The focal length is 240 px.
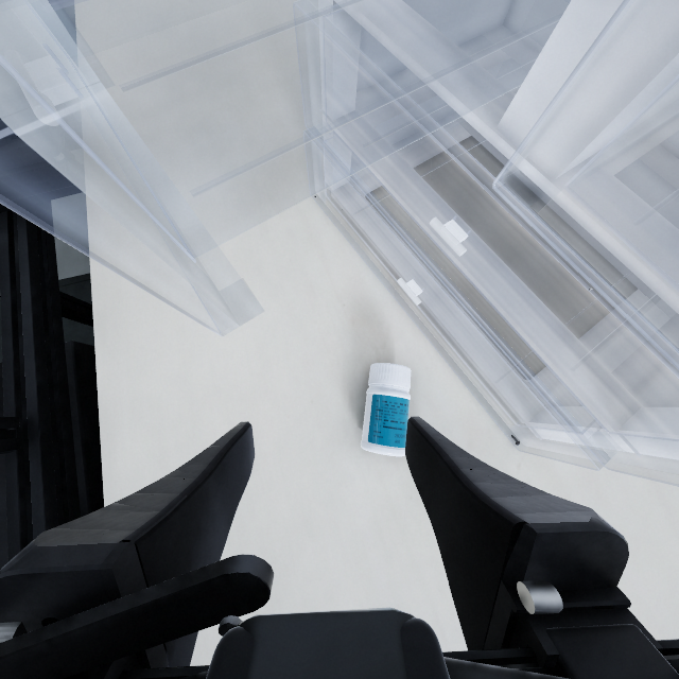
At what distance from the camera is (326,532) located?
201 mm

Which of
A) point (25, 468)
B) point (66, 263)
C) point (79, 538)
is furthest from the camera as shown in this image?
point (66, 263)

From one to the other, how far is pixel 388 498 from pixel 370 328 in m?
0.153

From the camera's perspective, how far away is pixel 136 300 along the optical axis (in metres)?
0.249

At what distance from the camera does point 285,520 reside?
0.663ft

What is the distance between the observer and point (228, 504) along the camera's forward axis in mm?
89

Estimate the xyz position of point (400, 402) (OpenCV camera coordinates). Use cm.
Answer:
(4.9, 5.0, 19.4)

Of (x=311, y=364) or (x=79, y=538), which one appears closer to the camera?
(x=79, y=538)

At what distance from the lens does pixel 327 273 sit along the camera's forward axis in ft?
0.863

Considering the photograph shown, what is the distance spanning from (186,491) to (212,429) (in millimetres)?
174

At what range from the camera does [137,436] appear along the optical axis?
0.708 ft

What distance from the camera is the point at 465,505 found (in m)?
0.068

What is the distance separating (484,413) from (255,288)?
0.846ft

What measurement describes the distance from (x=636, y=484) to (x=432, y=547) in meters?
0.193

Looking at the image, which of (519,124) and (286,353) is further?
(286,353)

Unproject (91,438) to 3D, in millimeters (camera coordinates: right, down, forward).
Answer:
(-436, 174, 429)

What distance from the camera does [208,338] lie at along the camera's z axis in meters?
0.240
